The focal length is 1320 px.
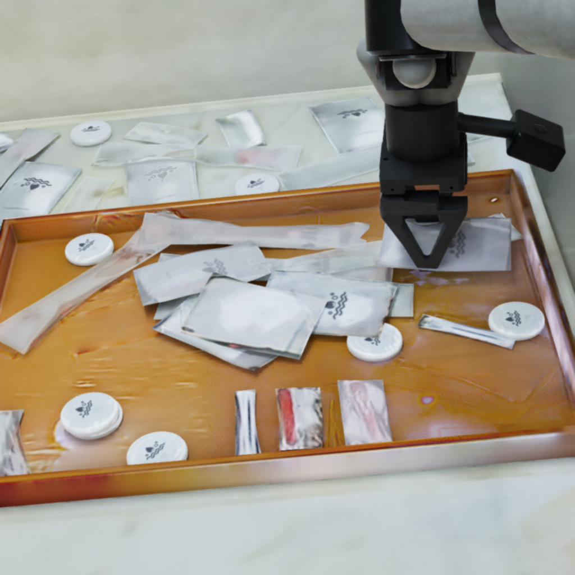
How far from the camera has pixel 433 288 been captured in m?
1.09

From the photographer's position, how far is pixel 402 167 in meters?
1.02

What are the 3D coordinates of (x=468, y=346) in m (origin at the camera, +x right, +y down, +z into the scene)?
(0.141, 0.046, 1.024)

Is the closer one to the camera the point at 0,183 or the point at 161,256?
the point at 161,256

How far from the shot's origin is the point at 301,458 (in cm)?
91.1

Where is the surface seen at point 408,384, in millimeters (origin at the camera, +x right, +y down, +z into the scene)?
(91, 73, 994)

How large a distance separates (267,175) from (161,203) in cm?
11.3

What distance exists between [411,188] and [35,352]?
33.9 centimetres

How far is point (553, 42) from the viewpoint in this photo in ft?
2.27

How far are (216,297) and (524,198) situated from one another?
0.29 meters

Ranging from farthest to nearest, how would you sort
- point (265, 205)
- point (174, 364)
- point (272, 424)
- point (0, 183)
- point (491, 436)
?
point (0, 183)
point (265, 205)
point (174, 364)
point (272, 424)
point (491, 436)

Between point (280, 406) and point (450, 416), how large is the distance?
0.412 feet

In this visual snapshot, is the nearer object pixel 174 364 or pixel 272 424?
pixel 272 424

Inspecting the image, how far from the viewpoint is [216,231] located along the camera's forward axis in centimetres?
116.5

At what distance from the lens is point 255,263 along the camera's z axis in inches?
44.02

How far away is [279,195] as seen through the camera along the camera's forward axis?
1.19m

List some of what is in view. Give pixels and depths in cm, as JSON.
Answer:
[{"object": "frosted long packet", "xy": [35, 319], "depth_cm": 109.0}, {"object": "round white soap", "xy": [385, 350], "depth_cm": 101.6}, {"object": "flat frosted packet", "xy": [196, 270], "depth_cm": 111.6}]

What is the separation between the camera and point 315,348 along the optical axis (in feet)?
3.41
